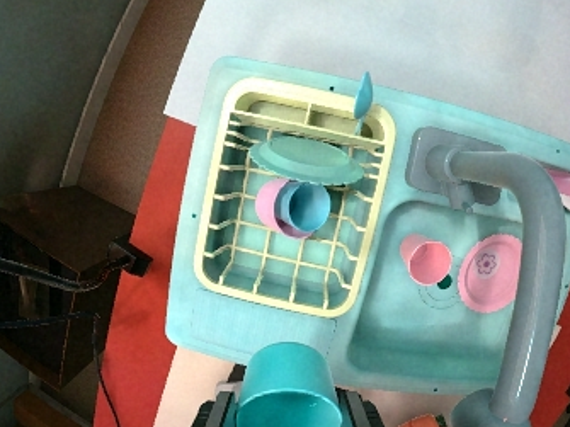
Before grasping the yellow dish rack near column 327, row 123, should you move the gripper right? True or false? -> True.
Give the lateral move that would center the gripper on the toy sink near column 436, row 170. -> Right: 10.5 cm.
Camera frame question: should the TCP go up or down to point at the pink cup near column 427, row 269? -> Up.
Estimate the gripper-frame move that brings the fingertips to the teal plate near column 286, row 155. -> Left: 0.1 cm, up: 13.0 cm and forward: 11.3 cm.
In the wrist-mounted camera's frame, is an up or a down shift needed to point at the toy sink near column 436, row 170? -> Up.
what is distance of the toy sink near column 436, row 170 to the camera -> About 24.1 cm.
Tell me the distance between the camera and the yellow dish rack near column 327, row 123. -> About 31.3 cm.
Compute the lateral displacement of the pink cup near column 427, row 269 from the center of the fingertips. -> Right: 13.4 cm.
